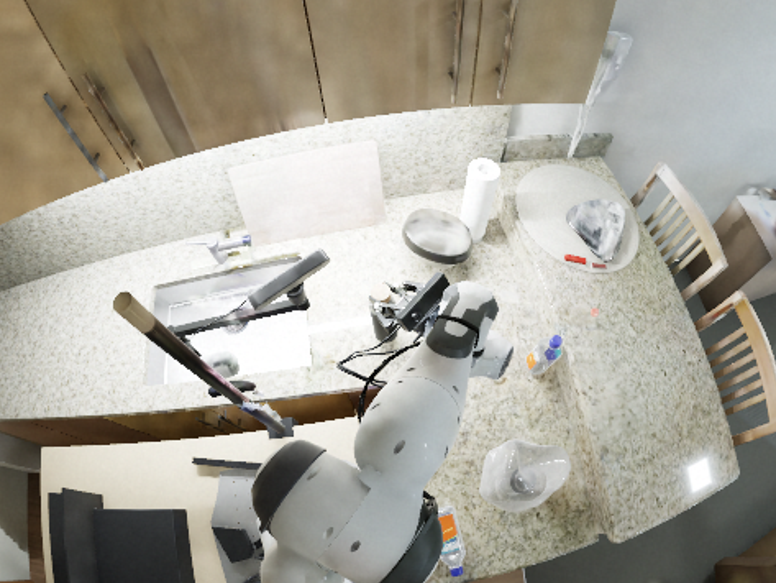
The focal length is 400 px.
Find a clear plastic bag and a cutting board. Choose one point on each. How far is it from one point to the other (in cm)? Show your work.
Clear plastic bag: at (532, 477), depth: about 77.7 cm
Cutting board: at (320, 201), depth: about 124.6 cm
Offset in the image plane: about 87.1 cm
Depth offset = 124.6 - 77.7 = 46.9 cm
Distance = sqrt(offset in the image plane^2 + depth offset^2) = sqrt(87.1^2 + 46.9^2) = 98.9 cm
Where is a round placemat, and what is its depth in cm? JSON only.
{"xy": [548, 232], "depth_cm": 109.6}
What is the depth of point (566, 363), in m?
0.943
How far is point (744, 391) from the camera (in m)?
0.812
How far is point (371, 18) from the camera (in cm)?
52.4
